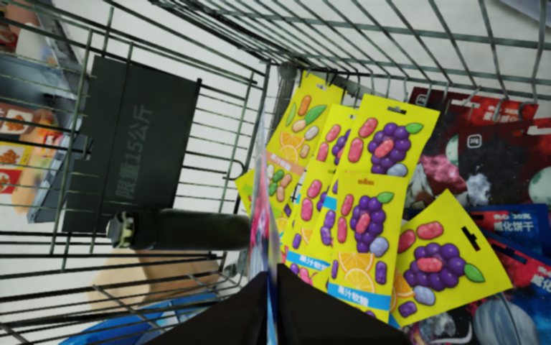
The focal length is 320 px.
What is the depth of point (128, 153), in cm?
49.3
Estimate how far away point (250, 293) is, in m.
0.092
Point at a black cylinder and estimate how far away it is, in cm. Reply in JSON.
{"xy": [229, 232], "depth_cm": 55.2}
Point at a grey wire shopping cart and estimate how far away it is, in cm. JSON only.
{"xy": [125, 103], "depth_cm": 47.8}
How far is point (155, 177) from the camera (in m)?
0.521
